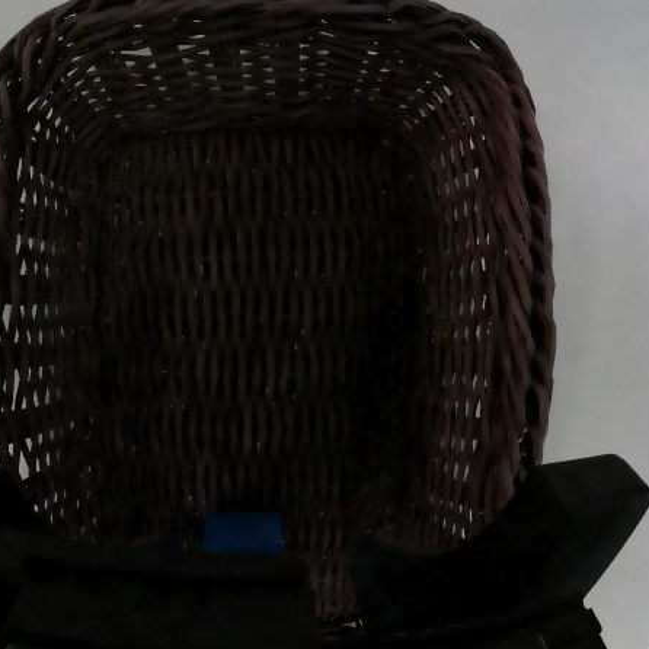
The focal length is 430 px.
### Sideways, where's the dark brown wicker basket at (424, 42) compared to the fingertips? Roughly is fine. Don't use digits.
Right: six centimetres

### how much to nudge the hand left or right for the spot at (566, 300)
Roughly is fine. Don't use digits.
Right: sixteen centimetres

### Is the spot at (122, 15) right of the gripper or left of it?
Left

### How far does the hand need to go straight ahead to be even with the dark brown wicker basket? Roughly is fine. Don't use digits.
Five centimetres

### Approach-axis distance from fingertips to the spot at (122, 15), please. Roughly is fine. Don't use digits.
Four centimetres

